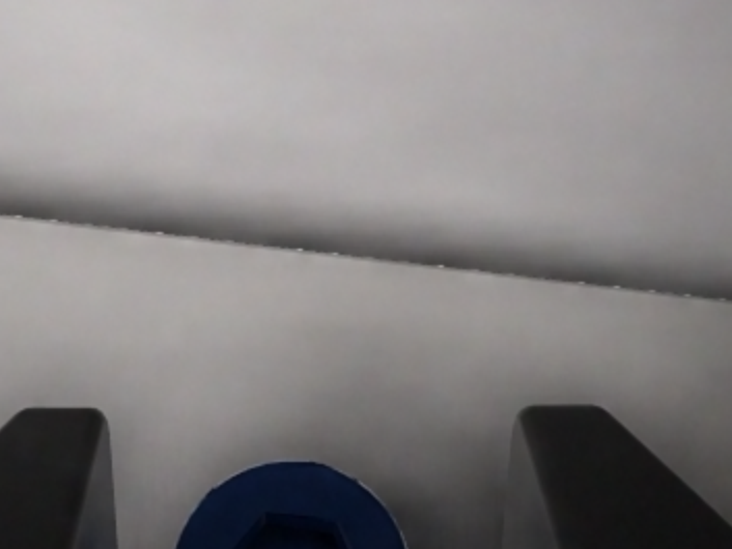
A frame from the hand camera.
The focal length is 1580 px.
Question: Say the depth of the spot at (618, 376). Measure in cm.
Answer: 10.0 cm

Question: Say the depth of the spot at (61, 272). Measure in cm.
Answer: 10.0 cm

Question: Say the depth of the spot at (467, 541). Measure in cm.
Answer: 9.7 cm

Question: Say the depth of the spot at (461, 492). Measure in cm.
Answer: 9.8 cm

